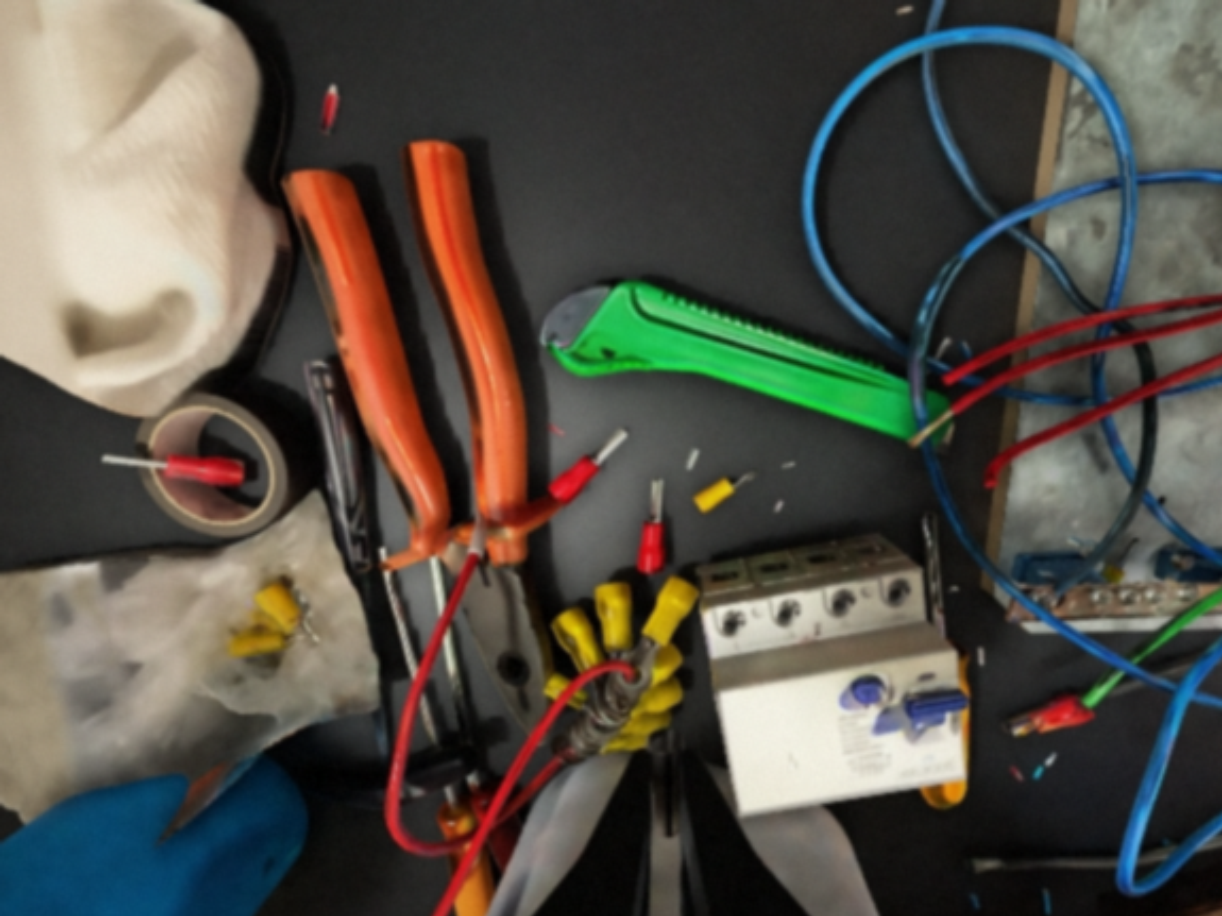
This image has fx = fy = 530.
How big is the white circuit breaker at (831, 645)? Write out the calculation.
True span ≈ 8.6 cm
Opposite edges: (815, 544), (857, 796)
Span in the image = √((857 - 815)² + (796 - 544)²) = 255 px
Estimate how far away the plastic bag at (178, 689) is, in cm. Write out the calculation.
True span ≈ 10.2 cm
Opposite edges: (140, 550), (209, 802)
Span in the image = √((209 - 140)² + (802 - 550)²) = 261 px
Distance from the camera = focal length · true span / span in the image = 530 · 10.2 / 261 = 20.7 cm
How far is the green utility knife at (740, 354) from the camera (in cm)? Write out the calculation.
True span ≈ 11.9 cm
Opposite edges: (586, 323), (909, 388)
Span in the image = √((909 - 586)² + (388 - 323)²) = 329 px
Distance from the camera = focal length · true span / span in the image = 530 · 11.9 / 329 = 19.2 cm
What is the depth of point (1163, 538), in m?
0.217
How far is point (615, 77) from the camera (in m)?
0.180
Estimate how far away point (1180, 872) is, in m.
0.276
